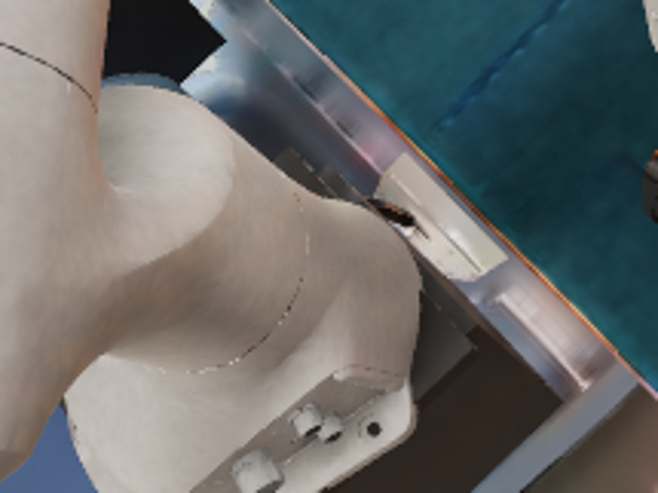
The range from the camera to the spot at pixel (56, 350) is 34.1 centimeters.
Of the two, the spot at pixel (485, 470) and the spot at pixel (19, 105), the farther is the spot at pixel (485, 470).
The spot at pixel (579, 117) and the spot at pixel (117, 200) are 35.2 centimeters apart.
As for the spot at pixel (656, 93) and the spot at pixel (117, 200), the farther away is the spot at pixel (656, 93).
